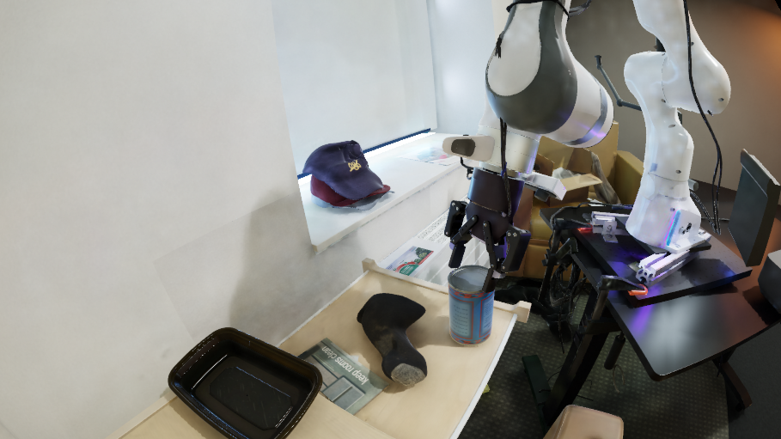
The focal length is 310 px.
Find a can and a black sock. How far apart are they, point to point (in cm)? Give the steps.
Can: pixel (466, 331), depth ≈ 46.5 cm
Black sock: pixel (381, 332), depth ≈ 46.6 cm
Offset across the image ≈ 13.4 cm
Depth offset = 46.6 − 46.5 = 0.1 cm
Total distance = √(offset across the image² + depth offset²) = √(13.4² + 0.1²) = 13.4 cm
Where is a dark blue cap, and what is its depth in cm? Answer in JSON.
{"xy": [348, 158], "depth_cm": 86.5}
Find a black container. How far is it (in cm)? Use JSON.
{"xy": [228, 377], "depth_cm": 39.8}
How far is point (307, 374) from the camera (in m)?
0.38
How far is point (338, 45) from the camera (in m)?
1.05
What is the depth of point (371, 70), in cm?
123.0
